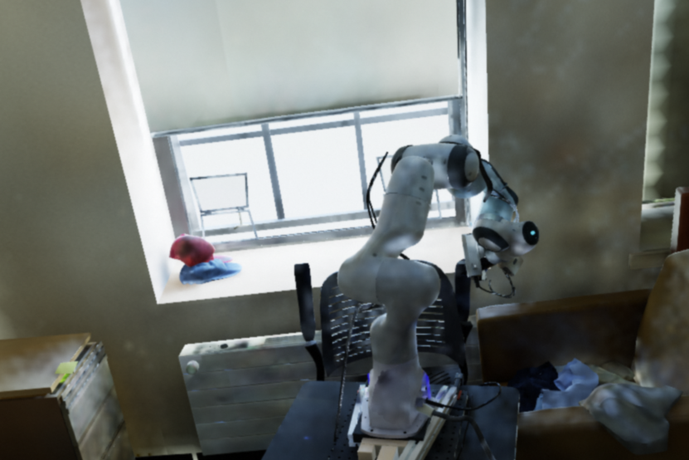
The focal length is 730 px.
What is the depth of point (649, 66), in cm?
232.9
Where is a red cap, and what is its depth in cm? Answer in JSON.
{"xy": [191, 246], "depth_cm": 289.1}
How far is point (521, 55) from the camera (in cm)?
233.6
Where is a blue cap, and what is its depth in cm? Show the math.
Pixel: (185, 276)
Edges: (179, 277), (240, 264)
Size in pixels = √((240 - 179)² + (277 - 264)²) = 62 px
Real size ≈ 25.2 cm
Distance from the camera = focal length · real size / size in pixels = 730 · 25.2 / 62 = 296.7 cm
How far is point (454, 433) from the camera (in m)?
1.77
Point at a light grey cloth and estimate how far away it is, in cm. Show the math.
Pixel: (610, 402)
Edges: (581, 400), (669, 424)
Size in pixels = √((669 - 581)² + (424 - 400)²) = 91 px
Real size ≈ 22.9 cm
Distance from the camera = focal length · real size / size in pixels = 730 · 22.9 / 91 = 183.7 cm
